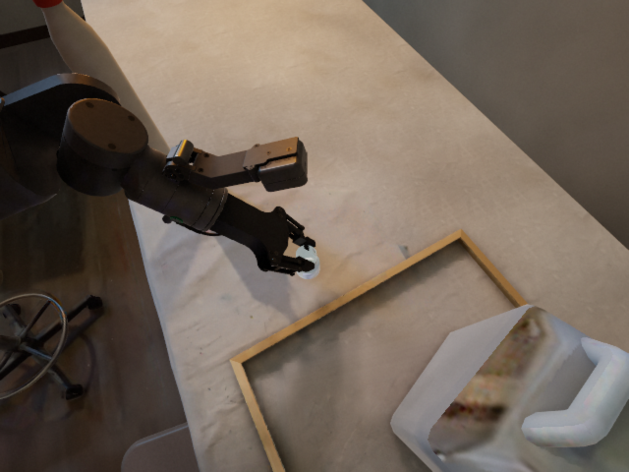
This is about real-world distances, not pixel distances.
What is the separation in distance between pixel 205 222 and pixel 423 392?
296mm

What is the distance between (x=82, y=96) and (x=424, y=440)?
403 mm

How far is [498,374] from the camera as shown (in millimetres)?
231

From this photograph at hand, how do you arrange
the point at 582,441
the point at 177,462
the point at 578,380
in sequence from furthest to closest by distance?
the point at 177,462 → the point at 578,380 → the point at 582,441

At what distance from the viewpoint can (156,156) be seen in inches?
10.69

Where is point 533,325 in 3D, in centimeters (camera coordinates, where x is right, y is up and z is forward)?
(19.2, -7.9, 25.0)

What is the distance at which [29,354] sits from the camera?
1146mm

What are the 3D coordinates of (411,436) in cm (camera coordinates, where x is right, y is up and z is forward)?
(8.7, -17.9, 25.5)

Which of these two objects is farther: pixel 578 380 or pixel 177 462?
pixel 177 462

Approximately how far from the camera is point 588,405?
19.4cm

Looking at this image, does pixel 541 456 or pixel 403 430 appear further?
pixel 403 430

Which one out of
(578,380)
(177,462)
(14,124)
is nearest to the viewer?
(578,380)

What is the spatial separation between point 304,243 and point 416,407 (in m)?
0.234

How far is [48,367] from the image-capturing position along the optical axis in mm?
1064

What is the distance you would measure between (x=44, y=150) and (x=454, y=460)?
17.08 inches

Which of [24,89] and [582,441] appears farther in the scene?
[24,89]

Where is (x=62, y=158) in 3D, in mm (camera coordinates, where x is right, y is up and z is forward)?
(-220, 67, 248)

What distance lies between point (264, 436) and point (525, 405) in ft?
0.964

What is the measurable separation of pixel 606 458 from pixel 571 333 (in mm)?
88

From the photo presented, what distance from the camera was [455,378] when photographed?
25.3cm

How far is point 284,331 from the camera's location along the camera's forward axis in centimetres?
41.7

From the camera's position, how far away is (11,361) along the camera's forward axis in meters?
1.136

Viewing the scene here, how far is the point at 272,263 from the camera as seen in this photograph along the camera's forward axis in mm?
338
